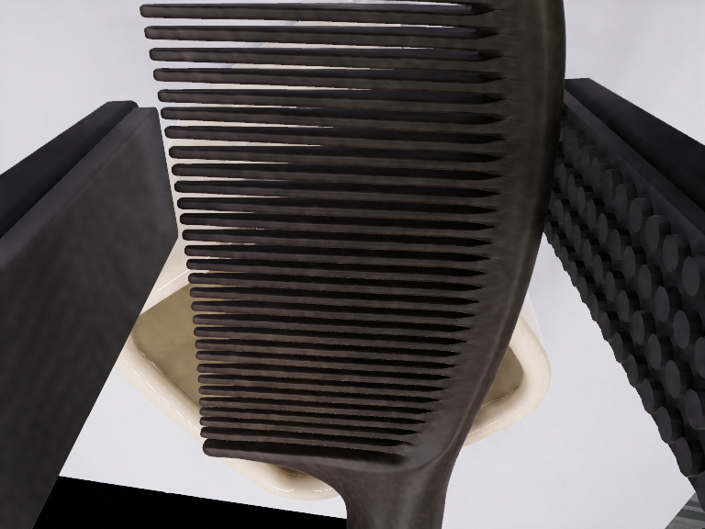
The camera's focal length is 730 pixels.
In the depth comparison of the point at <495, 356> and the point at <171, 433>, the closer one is the point at <495, 356>.
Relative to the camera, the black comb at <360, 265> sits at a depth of 4.2 inches.
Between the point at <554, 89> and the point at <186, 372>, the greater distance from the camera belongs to the point at <186, 372>.
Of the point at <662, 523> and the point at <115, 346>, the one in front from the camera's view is the point at <115, 346>.
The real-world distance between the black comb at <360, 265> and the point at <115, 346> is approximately 1.5 inches.
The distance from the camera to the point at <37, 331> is 2.4 inches.
